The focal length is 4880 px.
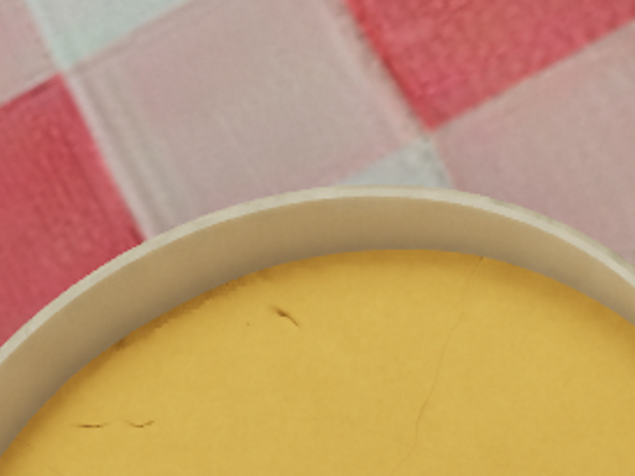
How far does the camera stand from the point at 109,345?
61.6cm

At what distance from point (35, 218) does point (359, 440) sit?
0.103m

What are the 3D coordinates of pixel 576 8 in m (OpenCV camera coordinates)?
(0.036, -0.032, 0.676)

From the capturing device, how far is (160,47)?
0.694 metres

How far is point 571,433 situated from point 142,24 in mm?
133

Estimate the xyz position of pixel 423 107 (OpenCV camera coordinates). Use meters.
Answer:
(0.015, -0.018, 0.675)

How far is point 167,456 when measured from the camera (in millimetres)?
605

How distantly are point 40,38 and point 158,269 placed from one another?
99 millimetres

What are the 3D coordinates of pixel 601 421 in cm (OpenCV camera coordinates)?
(3.4, 2.2, 58.8)

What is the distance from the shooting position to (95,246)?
0.681m

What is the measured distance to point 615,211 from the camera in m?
0.658

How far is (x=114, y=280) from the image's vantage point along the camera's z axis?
1.996 ft

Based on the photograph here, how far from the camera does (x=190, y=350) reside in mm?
612

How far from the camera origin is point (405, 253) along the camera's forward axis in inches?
23.98

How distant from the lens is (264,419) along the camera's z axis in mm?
603
